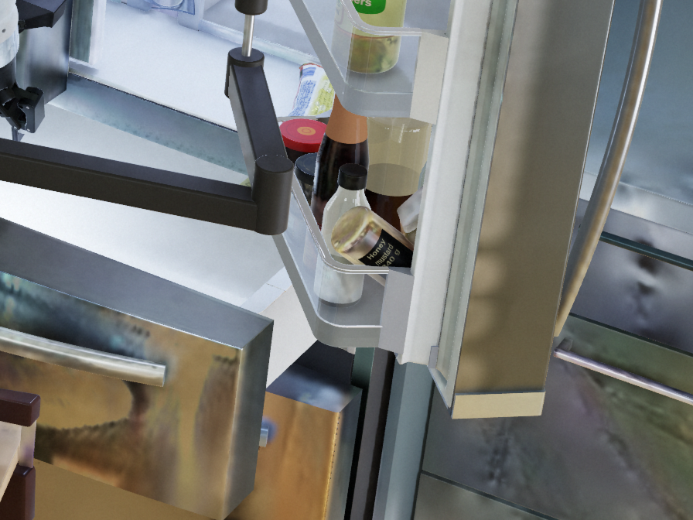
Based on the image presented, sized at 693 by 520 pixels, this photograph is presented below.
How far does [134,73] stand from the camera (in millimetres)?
3512

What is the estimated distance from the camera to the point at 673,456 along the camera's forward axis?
11.544 ft

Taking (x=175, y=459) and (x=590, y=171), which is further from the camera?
(x=590, y=171)

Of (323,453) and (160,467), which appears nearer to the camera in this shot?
(160,467)

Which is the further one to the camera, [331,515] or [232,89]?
[331,515]

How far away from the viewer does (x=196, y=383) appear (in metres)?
3.109

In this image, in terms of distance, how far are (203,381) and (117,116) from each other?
20.50 inches

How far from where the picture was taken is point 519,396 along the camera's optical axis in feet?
9.725

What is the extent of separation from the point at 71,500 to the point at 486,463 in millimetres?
547

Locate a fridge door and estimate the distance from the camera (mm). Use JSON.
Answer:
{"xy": [495, 70], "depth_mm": 2781}

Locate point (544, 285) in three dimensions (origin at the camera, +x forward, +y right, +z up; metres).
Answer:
(2.901, 0.206, -0.026)

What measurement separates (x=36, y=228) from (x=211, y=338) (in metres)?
0.537

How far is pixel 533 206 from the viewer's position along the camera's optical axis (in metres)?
2.846

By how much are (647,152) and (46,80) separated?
0.750 m

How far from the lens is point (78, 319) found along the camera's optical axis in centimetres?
313.0

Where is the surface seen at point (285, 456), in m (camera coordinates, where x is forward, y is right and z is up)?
(3.483, -0.077, -0.246)

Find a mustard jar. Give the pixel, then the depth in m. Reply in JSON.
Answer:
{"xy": [384, 250], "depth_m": 2.902}

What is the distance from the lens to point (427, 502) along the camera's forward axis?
3716 mm

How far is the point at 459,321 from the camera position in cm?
291.4
